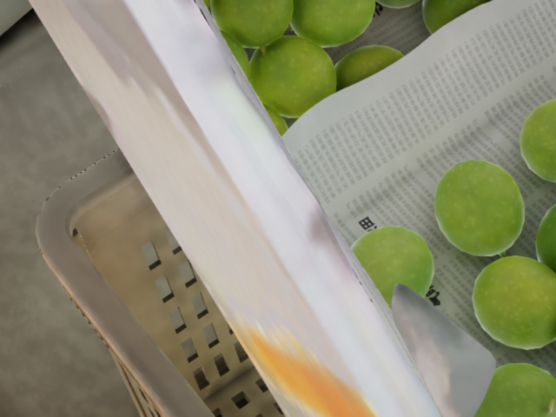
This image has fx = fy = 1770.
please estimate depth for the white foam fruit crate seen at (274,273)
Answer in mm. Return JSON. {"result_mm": 969}
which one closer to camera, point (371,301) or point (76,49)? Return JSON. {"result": "point (371,301)"}
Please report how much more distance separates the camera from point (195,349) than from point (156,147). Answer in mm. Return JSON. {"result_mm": 328}
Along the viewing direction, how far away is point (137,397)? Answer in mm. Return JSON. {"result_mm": 1372}
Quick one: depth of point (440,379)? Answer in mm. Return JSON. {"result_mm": 932}
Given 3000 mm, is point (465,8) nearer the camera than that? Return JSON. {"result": true}
